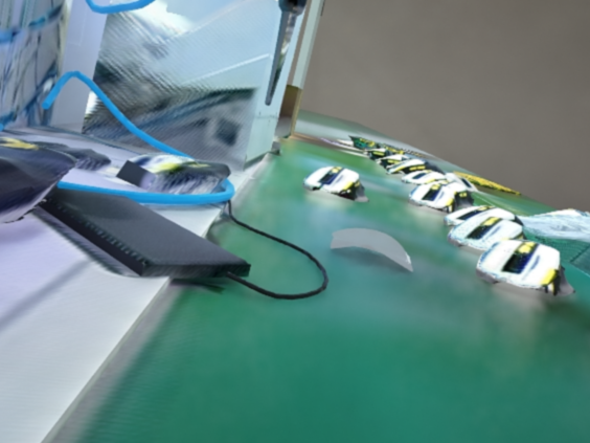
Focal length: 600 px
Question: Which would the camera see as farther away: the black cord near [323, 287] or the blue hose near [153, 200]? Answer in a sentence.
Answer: Ranking the black cord near [323, 287] and the blue hose near [153, 200] by depth, the farther comes out as the blue hose.

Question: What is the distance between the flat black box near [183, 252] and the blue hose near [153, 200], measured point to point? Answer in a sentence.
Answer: The vector from the flat black box near [183, 252] to the blue hose near [153, 200] has a length of 13.8 cm.

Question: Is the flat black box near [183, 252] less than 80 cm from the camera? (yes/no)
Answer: Yes.

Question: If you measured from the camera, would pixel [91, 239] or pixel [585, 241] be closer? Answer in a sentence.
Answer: Of pixel [91, 239] and pixel [585, 241], nearest the camera position is pixel [91, 239].

